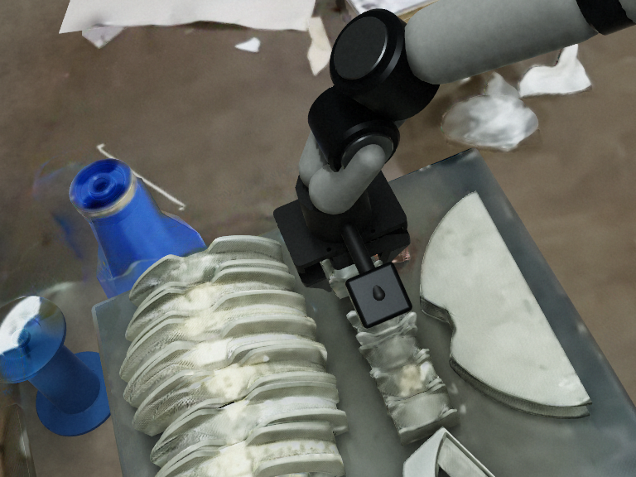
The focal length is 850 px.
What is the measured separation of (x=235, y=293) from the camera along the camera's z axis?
30.89 inches

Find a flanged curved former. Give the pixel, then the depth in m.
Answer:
(135, 368), 0.812 m

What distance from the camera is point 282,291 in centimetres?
80.8

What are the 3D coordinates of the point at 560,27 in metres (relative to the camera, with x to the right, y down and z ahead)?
(0.145, -0.126, 0.507)

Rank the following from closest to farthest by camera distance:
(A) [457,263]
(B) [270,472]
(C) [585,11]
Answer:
(C) [585,11], (B) [270,472], (A) [457,263]

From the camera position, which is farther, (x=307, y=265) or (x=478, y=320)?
(x=478, y=320)

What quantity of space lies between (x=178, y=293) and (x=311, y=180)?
0.213 meters

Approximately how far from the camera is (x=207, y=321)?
783 millimetres

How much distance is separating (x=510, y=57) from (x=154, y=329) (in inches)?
16.37

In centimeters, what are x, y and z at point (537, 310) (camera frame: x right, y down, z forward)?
(19.9, 6.5, 76.8)

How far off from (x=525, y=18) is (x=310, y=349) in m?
0.370

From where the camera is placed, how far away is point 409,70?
1.892 feet

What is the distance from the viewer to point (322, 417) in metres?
0.733

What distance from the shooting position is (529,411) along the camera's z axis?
2.446ft

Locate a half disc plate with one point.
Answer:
(500, 341)

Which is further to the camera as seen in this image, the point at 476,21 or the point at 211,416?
the point at 211,416

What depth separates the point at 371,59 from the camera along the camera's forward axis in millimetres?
572

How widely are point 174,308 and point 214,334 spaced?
2.35 inches

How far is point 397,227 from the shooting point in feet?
2.332
